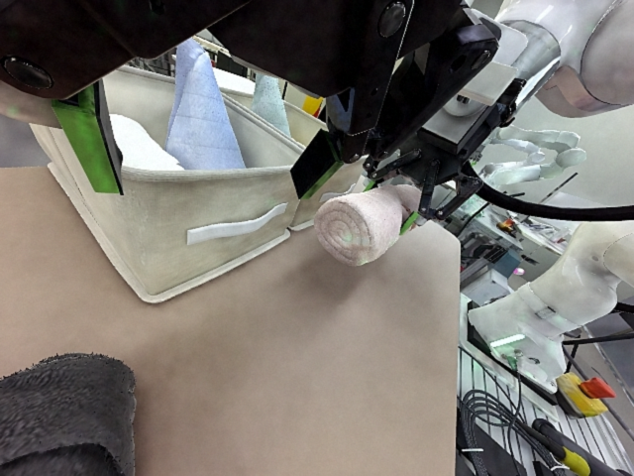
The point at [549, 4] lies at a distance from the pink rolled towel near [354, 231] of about 26.5 centimetres.
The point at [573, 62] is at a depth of 19.4 centimetres.
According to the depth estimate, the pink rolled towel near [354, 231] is 20.1 centimetres from the camera.
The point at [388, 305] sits 32.1 centimetres from the camera.
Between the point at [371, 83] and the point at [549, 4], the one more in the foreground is the point at [371, 83].
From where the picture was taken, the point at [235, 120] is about 33.1 centimetres away.
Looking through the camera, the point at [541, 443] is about 37.5 centimetres away.
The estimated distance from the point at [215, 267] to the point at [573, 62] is 44.2 centimetres.
